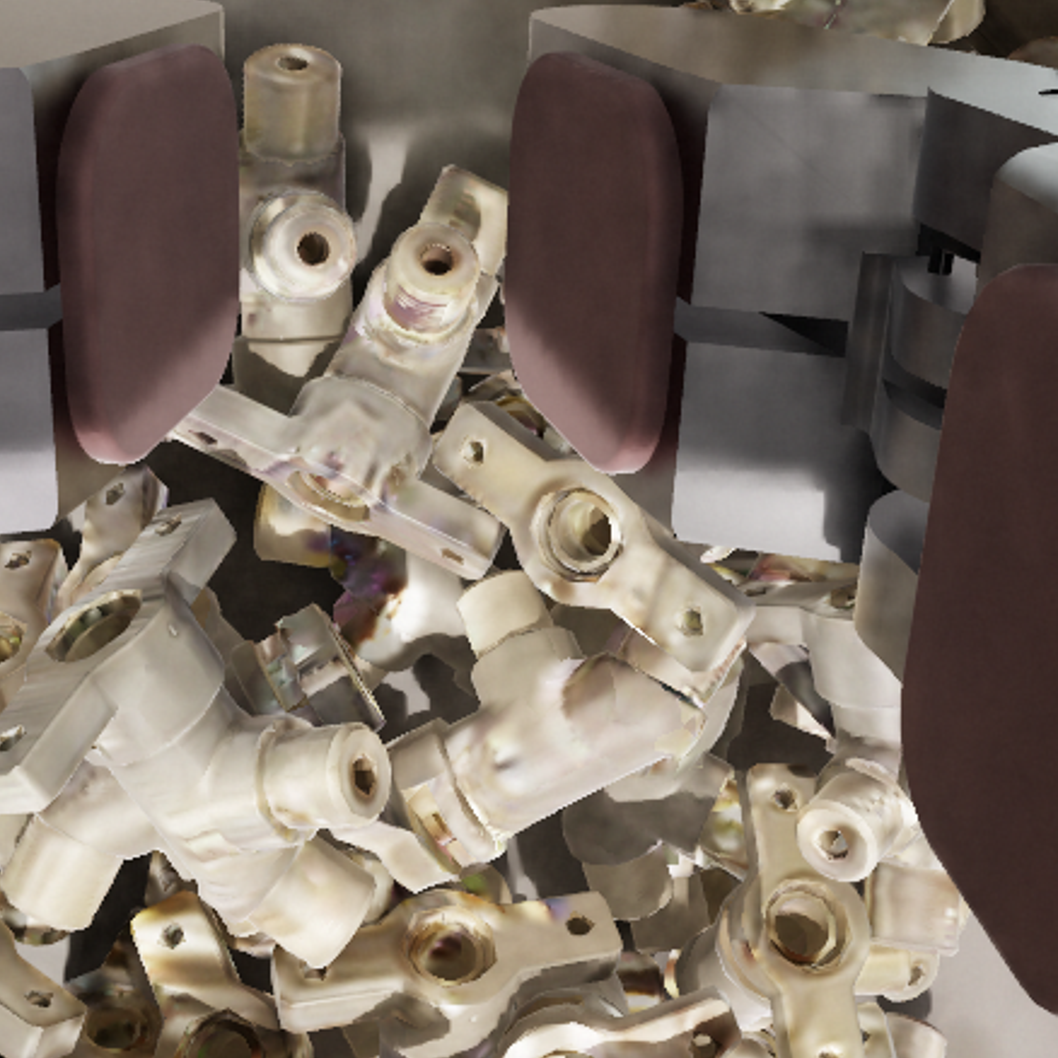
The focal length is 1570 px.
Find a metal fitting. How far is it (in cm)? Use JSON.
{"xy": [368, 479], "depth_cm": 15.8}
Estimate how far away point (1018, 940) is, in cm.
6.8
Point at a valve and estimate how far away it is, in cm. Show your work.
Pixel: (146, 679)
Edge pixels: (51, 625), (371, 822)
Span in the image = √((371 - 51)² + (822 - 625)²) = 376 px
Real span ≈ 3.4 cm
Depth = focal length × real span / span in the image = 1570 × 3.4 / 376 = 14.2 cm
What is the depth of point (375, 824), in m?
0.150
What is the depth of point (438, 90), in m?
0.188
